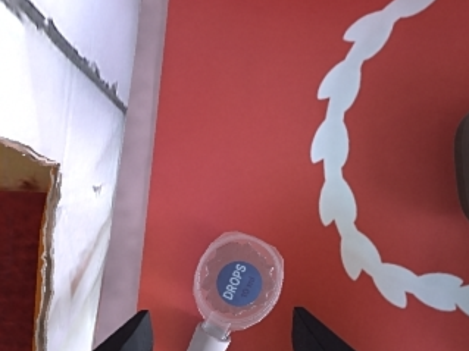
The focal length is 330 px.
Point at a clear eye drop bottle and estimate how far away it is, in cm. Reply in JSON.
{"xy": [255, 275], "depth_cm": 12.2}
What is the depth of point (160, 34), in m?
0.138
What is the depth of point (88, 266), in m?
0.123
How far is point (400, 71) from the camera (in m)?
0.134
